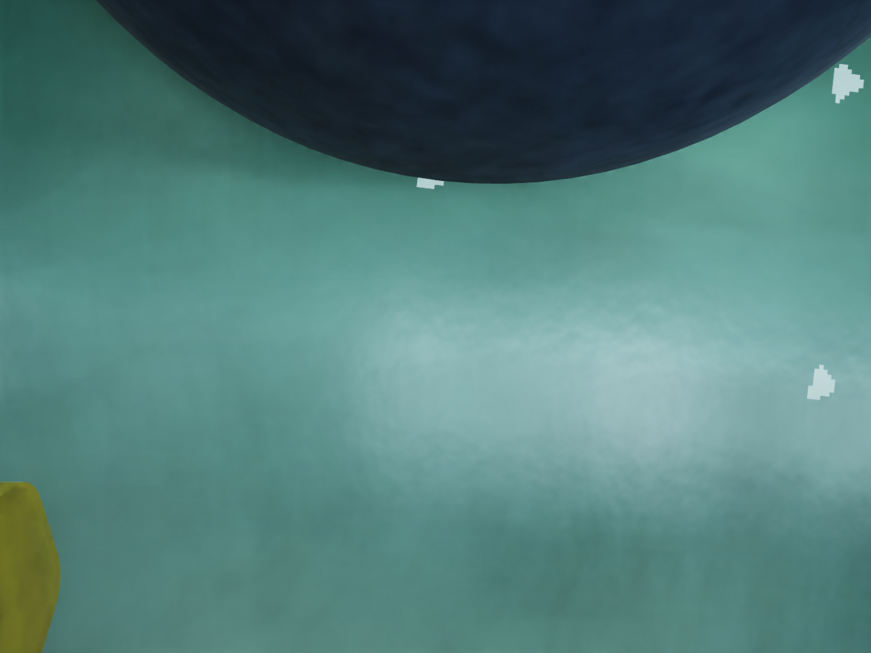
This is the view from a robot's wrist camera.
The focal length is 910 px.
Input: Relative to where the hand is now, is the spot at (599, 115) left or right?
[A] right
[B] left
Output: A
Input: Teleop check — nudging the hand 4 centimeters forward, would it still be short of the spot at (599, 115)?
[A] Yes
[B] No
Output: B
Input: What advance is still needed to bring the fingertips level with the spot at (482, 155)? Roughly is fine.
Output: 3 centimeters
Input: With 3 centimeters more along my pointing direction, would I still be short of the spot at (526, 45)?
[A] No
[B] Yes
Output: A
